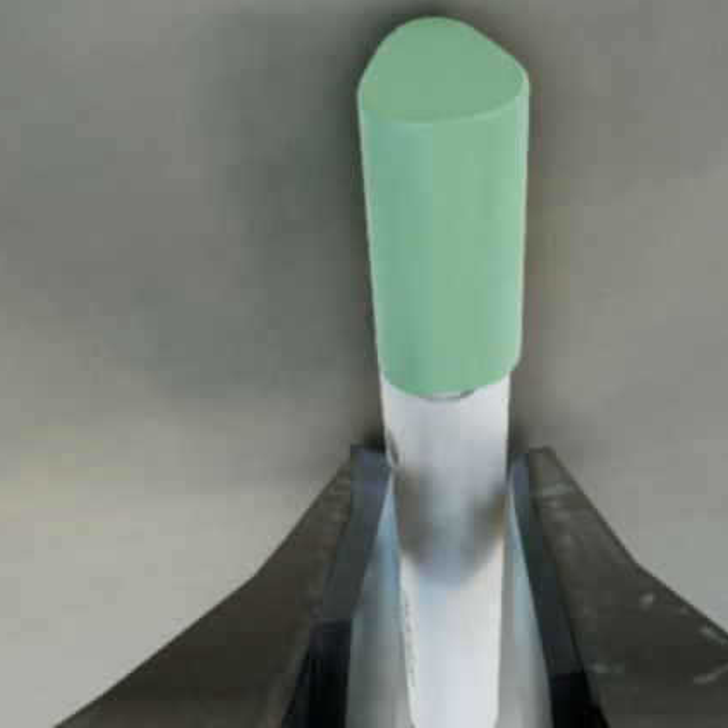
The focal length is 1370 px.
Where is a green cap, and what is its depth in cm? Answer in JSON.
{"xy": [436, 119], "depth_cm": 9.6}
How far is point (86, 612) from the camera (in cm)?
18.2
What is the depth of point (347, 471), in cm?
13.6
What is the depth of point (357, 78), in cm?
10.9
